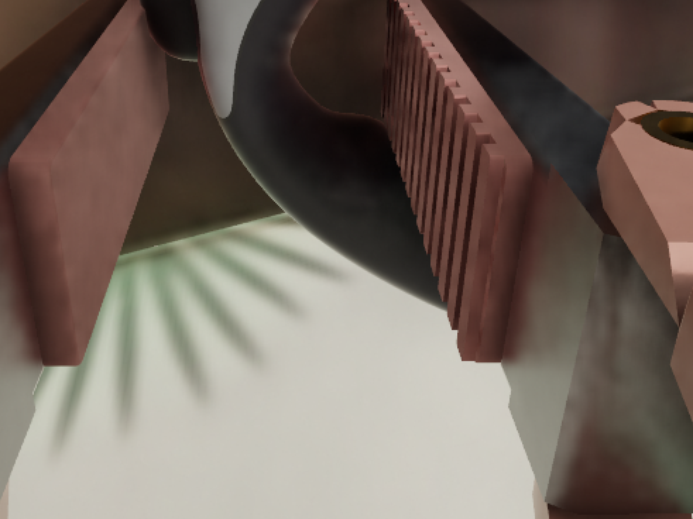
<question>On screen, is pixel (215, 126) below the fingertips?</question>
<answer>Yes.</answer>
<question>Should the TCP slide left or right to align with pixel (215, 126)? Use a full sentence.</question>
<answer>Relative to the end effector, pixel (215, 126) falls on the left.</answer>
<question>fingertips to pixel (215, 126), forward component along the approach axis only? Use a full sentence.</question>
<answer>Along the gripper's pointing direction, pixel (215, 126) lies ahead of the fingertips by 0.031 m.</answer>
